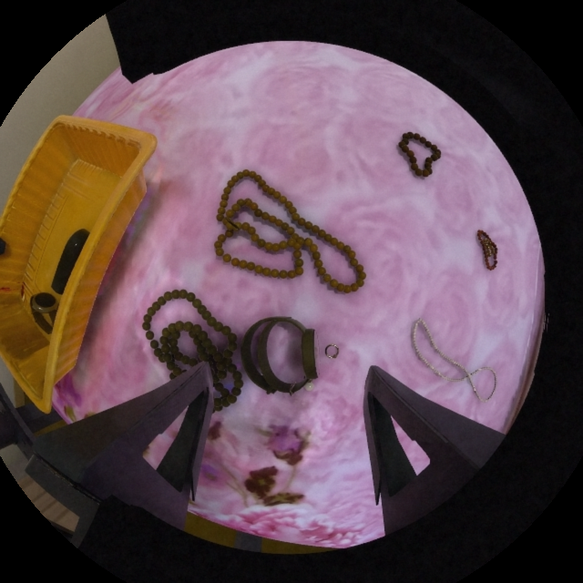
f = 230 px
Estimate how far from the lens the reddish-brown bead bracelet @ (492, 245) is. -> Somewhere near 20.8 cm.
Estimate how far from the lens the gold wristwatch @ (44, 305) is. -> Somewhere near 14.5 cm.
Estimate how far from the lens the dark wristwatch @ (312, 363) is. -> Somewhere near 15.4 cm.
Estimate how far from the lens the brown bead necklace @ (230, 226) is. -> Somewhere near 18.4 cm.
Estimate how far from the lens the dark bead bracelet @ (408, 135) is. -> Somewhere near 20.5 cm.
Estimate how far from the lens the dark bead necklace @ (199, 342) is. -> Somewhere near 18.1 cm.
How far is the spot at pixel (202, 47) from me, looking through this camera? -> Close to 0.8 cm.
